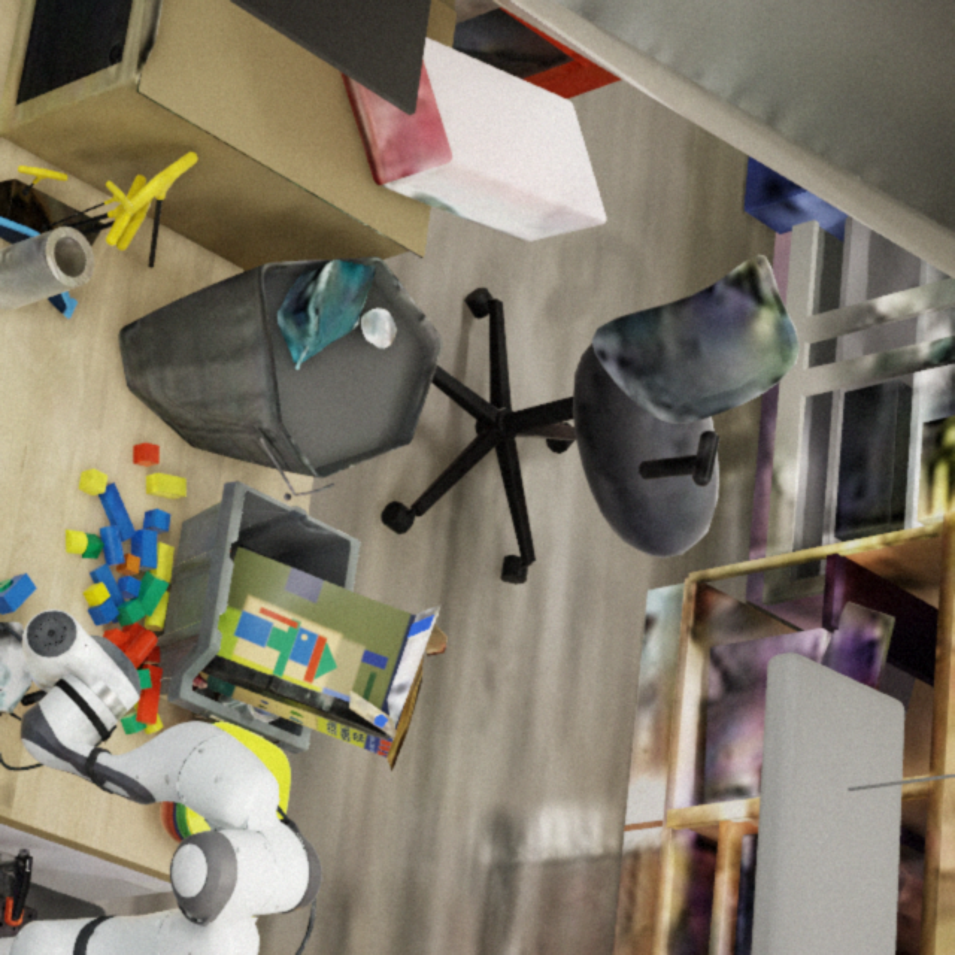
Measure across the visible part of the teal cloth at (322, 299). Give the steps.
True span ≈ 12.1 cm
Edge pixels: (303, 272), (347, 334)
Apparent span = √((347 − 303)² + (334 − 272)²) = 76 px
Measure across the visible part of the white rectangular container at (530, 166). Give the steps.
True span ≈ 44.7 cm
Edge pixels: (346, 88), (598, 189)
Apparent span = √((598 − 346)² + (189 − 88)²) = 271 px
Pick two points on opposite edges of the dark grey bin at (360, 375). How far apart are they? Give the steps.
True span ≈ 43.6 cm
Edge pixels: (175, 432), (420, 310)
Apparent span = √((420 − 175)² + (432 − 310)²) = 274 px
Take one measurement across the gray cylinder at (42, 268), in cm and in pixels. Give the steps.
True span ≈ 9.2 cm
Edge pixels: (32, 237), (52, 296)
Apparent span = √((52 − 32)² + (296 − 237)²) = 62 px
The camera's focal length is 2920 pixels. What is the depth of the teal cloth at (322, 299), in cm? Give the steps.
Depth = focal length × true span ÷ apparent span = 2920 × 12.1 ÷ 76 = 464.9 cm
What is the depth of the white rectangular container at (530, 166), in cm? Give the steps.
Depth = focal length × true span ÷ apparent span = 2920 × 44.7 ÷ 271 = 481.6 cm
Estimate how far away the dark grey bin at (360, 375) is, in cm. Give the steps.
Depth = focal length × true span ÷ apparent span = 2920 × 43.6 ÷ 274 = 464.6 cm
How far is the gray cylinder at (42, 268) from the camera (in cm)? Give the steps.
Depth = focal length × true span ÷ apparent span = 2920 × 9.2 ÷ 62 = 433.3 cm
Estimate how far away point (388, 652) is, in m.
4.469
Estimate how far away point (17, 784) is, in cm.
428.3
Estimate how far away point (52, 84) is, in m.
4.407
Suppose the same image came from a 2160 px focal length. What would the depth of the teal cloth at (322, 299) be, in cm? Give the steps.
Depth = focal length × true span ÷ apparent span = 2160 × 12.1 ÷ 76 = 343.9 cm
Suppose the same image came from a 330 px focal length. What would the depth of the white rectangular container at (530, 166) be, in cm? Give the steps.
Depth = focal length × true span ÷ apparent span = 330 × 44.7 ÷ 271 = 54.4 cm
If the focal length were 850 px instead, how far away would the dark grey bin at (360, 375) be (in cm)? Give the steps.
Depth = focal length × true span ÷ apparent span = 850 × 43.6 ÷ 274 = 135.3 cm
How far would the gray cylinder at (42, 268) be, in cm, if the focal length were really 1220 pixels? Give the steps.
Depth = focal length × true span ÷ apparent span = 1220 × 9.2 ÷ 62 = 181.0 cm
